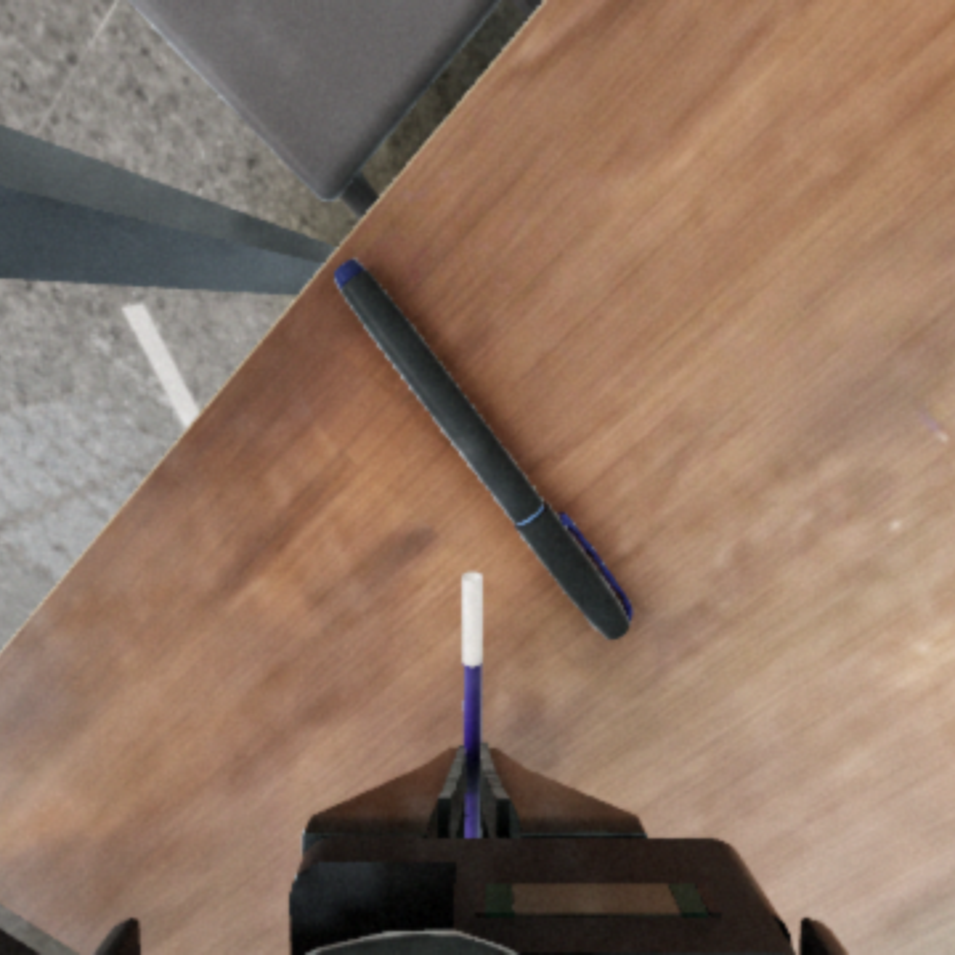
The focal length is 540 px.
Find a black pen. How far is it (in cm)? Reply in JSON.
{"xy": [393, 324], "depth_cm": 16.0}
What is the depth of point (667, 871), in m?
0.08
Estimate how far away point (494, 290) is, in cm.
16.6
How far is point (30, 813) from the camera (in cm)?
24.4
